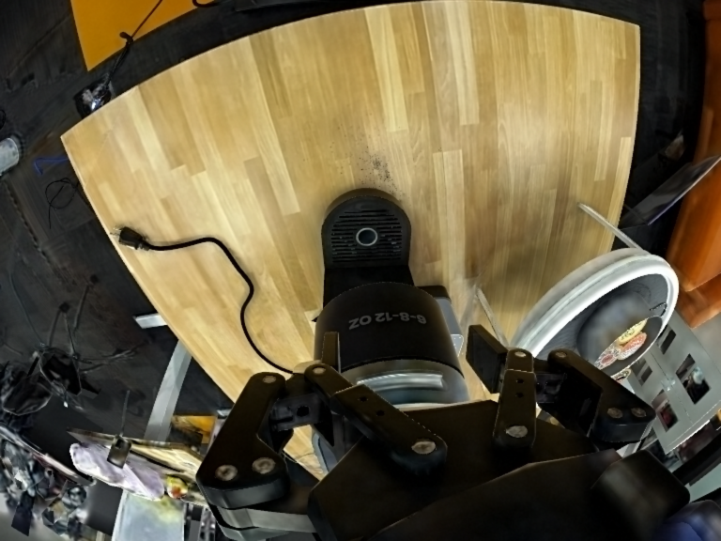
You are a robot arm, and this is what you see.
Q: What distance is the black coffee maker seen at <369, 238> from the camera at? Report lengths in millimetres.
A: 457 mm
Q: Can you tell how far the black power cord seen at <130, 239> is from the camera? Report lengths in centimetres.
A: 40.5 cm
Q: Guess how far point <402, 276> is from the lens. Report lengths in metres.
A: 0.436 m
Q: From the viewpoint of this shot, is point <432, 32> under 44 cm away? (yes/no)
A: yes
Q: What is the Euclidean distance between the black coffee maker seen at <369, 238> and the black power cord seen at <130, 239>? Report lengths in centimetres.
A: 37.6 cm
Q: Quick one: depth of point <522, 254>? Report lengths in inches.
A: 19.5 in
